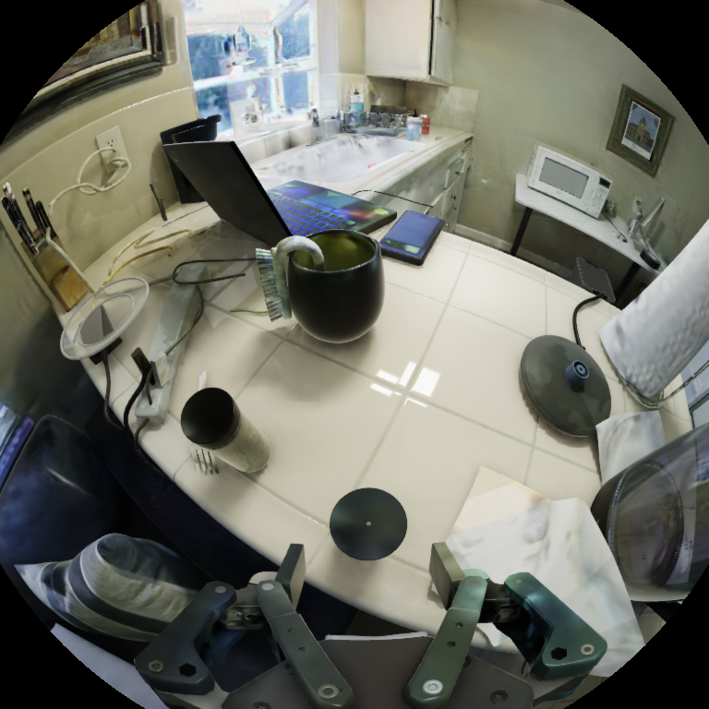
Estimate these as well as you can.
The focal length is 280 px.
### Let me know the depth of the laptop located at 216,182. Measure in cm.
34.3 cm

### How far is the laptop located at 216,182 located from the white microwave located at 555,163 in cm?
184.0 cm

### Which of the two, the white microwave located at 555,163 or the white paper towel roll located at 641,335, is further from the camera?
the white microwave

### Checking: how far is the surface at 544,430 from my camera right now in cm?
25.5 cm

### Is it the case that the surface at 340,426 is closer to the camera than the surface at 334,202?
yes

